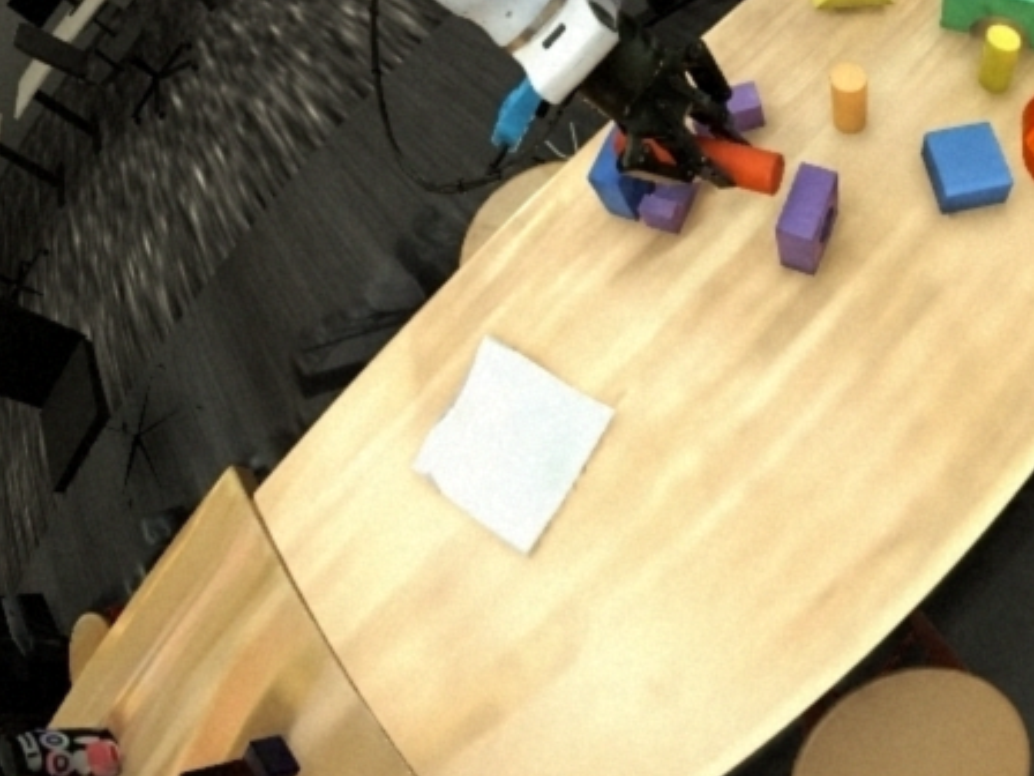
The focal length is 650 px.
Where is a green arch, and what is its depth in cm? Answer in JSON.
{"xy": [975, 1], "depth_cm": 58.1}
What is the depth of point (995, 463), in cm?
49.3
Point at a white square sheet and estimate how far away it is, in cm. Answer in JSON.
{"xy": [534, 421], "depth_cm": 65.4}
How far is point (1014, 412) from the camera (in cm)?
50.0
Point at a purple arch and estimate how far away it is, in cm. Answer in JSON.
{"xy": [670, 218], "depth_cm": 64.0}
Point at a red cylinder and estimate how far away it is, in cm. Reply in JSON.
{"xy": [748, 160], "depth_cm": 52.2}
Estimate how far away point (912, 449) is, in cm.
52.5
